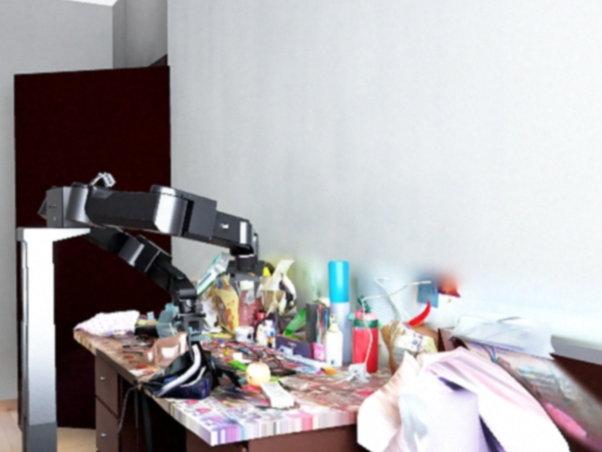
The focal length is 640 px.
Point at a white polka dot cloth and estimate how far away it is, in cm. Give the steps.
Location: (107, 328)
Endpoints: (76, 326), (136, 321)
Apparent size = √((136 − 76)² + (326 − 321)²) = 60 px
True size ≈ 23.1 cm
Distance = focal length × true size ÷ apparent size = 640 × 23.1 ÷ 60 = 246.4 cm
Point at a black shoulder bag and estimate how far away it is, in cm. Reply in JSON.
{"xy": [202, 361], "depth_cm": 170.9}
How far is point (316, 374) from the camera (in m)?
1.819
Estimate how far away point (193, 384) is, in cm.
159.1
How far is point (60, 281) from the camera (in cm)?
366.4
